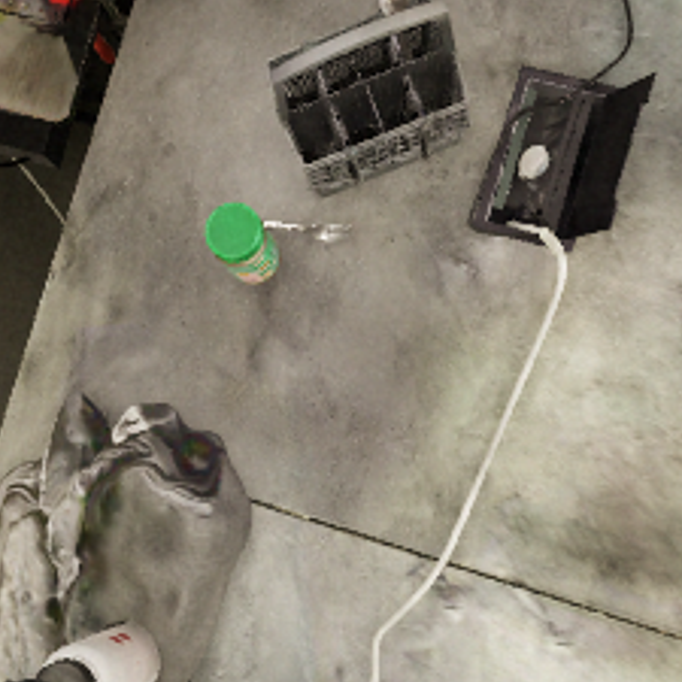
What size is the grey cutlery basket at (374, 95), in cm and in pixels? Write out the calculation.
Real size ≈ 22.9 cm
Edges: (285, 129), (457, 60)
Apparent size = √((457 − 285)² + (129 − 60)²) = 185 px
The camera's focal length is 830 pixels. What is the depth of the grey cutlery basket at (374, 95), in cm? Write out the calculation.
Depth = focal length × real size / apparent size = 830 × 22.9 / 185 = 102.7 cm
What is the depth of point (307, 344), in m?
1.137
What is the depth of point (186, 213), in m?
1.166
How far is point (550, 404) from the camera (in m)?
1.093
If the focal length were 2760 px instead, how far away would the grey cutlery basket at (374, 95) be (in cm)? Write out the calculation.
Depth = focal length × real size / apparent size = 2760 × 22.9 / 185 = 341.6 cm
